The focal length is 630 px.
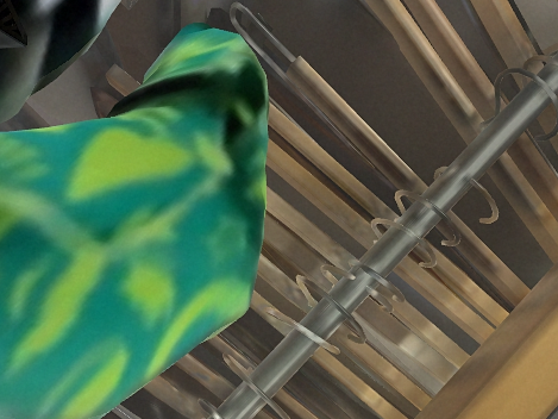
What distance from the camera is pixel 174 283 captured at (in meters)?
0.20

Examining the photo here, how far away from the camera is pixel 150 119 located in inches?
8.08

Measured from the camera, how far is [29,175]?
19.4 cm

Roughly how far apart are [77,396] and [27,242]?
6.0 cm

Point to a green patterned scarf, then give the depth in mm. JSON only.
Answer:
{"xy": [151, 195], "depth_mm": 198}

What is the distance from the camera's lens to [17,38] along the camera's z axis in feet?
0.53

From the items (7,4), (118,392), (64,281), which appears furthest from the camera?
(118,392)

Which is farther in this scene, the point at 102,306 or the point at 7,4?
the point at 102,306

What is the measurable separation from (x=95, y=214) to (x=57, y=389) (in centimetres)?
6.5

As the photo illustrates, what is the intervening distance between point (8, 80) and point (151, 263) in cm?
8.8

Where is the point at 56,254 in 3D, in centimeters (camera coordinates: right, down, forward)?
(-6.9, 1.4, 19.3)

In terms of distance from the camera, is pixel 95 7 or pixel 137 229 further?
pixel 95 7

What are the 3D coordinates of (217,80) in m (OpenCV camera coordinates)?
(-0.021, -0.042, 0.209)

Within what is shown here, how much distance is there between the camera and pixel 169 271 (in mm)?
200

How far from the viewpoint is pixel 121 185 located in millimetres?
197

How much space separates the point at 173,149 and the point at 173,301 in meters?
0.05

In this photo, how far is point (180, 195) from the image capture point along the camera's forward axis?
0.655ft

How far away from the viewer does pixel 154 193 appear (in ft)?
0.65
